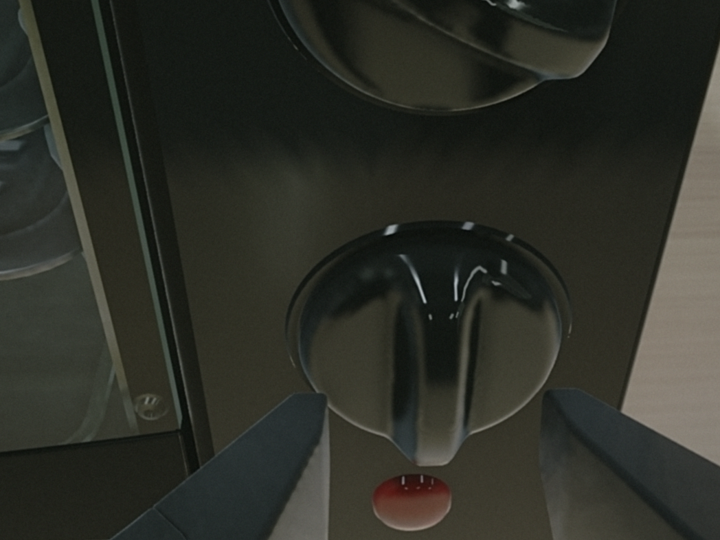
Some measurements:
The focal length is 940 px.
1. At what distance from the camera does the spot at <712, 430> appear? Report lengths in centimeters. A rough figure will do.
Roughly 22 centimeters
2. Measure how far the spot at <712, 430> and the spot at <219, 506> are from each other. Report lengths in centimeters. A rough figure will do.
Roughly 17 centimeters
3. How far is the spot at <229, 527> from me, looking through this camera? Report lengths in centimeters. A rough figure will do.
Roughly 7 centimeters
4. please estimate depth for the spot at <506, 398>
Report lengths in centimeters. A rough figure will do.
Roughly 13 centimeters
5. How far away from the viewer does the spot at <680, 411> sit? Report lengths in centimeters. A rough figure will do.
Roughly 22 centimeters
6. distance from camera to the spot at <124, 6>? Report lengths in centimeters. A rough figure will do.
Roughly 10 centimeters
7. Depth to the spot at <219, 506>, please. Report lengths in centimeters. A rough figure will do.
Roughly 8 centimeters
8. Report the depth value at the spot at <533, 272>. Report lengths in centimeters. A rough figure will do.
Roughly 12 centimeters
